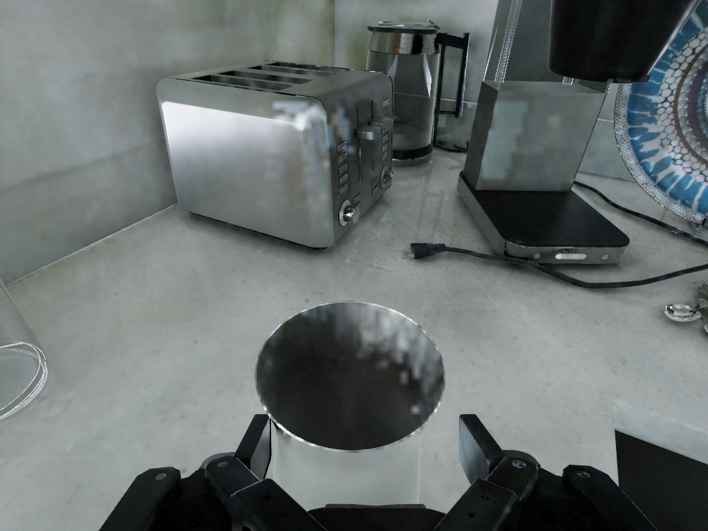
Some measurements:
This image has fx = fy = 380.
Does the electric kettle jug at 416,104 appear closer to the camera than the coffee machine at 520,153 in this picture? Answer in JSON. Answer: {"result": false}
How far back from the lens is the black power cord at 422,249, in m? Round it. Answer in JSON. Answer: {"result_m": 0.52}
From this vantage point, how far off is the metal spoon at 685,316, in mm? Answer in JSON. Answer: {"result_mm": 438}
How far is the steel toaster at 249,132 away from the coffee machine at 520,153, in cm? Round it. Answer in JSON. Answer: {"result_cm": 41}
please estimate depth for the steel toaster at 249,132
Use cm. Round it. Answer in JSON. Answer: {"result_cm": 46}
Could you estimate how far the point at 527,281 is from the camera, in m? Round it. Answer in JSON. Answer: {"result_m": 0.49}
